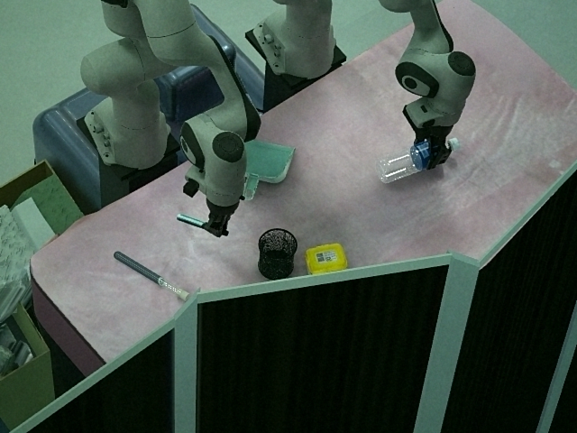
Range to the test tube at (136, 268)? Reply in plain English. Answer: From the look of it, the test tube at (136, 268) is 4.53 m from the camera.
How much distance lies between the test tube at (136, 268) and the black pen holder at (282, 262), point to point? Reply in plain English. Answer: Between the test tube at (136, 268) and the black pen holder at (282, 262), the distance is 0.34 m.
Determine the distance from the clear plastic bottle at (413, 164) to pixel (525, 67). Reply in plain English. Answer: Between the clear plastic bottle at (413, 164) and pixel (525, 67), the distance is 0.47 m.
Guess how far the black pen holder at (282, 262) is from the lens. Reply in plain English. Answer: The picture puts the black pen holder at (282, 262) at a depth of 4.49 m.
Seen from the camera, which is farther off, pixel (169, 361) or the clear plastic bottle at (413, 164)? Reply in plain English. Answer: When pixel (169, 361) and the clear plastic bottle at (413, 164) are compared by camera distance, the farther is the clear plastic bottle at (413, 164).
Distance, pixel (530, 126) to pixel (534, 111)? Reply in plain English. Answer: The actual distance between pixel (530, 126) and pixel (534, 111) is close to 0.05 m.
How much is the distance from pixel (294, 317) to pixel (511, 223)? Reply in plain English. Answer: Pixel (294, 317) and pixel (511, 223) sit about 1.31 m from each other.
